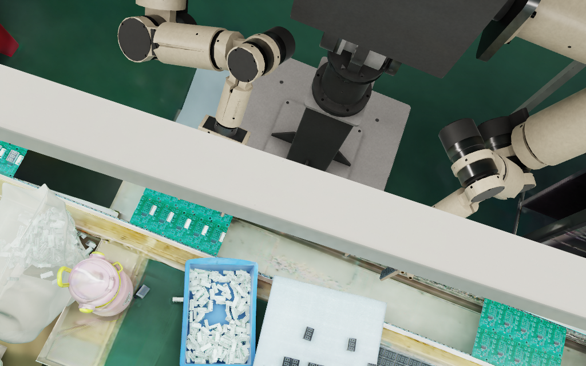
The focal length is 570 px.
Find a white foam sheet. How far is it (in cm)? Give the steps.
Position in the image: (332, 330)
Edge pixels: (263, 320), (379, 347)
Size in the image = √((379 − 263)² + (347 − 320)²) = 119 px
True size ≈ 21.6 cm
Distance from the camera = focal length × true size ÷ size in the image = 570 × 21.6 ÷ 119 = 103.5 cm
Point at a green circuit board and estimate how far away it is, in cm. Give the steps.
Position in the image: (194, 239)
Edge pixels: (138, 202), (220, 234)
Size in the image = √((220 − 138)² + (234 − 202)²) = 88 px
True size ≈ 17.6 cm
Distance from the camera = focal length × true size ÷ size in the image = 570 × 17.6 ÷ 88 = 114.0 cm
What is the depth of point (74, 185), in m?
1.869
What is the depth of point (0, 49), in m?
1.898
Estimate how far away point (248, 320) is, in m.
1.073
